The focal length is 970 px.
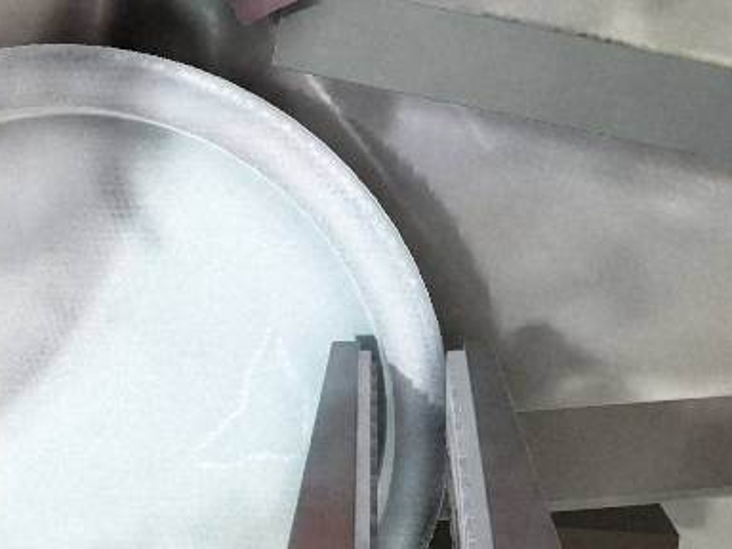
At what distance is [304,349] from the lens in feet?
0.577

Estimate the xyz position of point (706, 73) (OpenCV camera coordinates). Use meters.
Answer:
(0.065, -0.038, 0.183)

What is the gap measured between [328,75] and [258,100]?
2.6 cm

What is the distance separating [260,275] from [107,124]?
0.037 metres

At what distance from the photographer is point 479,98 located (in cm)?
18.4

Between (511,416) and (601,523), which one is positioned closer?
(511,416)

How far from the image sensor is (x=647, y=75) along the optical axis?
7.21 inches

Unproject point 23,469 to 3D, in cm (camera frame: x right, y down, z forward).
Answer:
(-6.4, 3.7, 18.1)

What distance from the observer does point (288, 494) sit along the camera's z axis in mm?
181

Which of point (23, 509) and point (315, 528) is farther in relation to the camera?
point (23, 509)

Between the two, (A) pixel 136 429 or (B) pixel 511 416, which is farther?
(A) pixel 136 429

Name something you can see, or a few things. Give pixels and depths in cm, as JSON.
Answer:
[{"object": "grey blade", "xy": [706, 105], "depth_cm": 18.4}]

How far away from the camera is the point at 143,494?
0.182 m

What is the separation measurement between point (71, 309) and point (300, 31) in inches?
2.62

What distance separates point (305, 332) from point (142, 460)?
39 mm

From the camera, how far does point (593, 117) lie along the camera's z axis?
185 millimetres

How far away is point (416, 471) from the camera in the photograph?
17.1 centimetres

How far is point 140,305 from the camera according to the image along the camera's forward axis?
175mm
